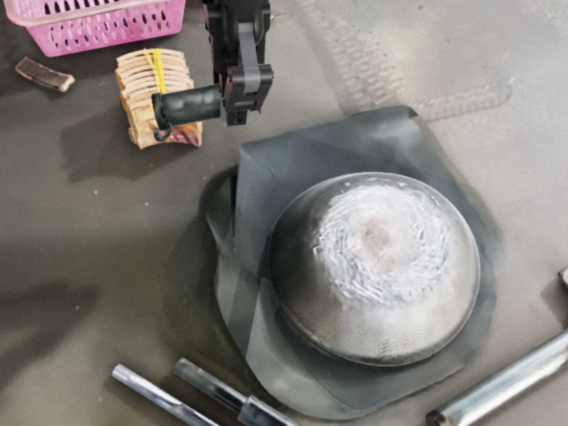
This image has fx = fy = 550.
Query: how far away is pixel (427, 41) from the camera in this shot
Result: 70.8 cm
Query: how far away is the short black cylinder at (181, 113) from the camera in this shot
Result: 42.1 cm
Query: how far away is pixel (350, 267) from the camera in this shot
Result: 46.1 cm
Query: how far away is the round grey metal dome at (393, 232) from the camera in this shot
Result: 48.3 cm
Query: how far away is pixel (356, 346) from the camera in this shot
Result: 45.9 cm
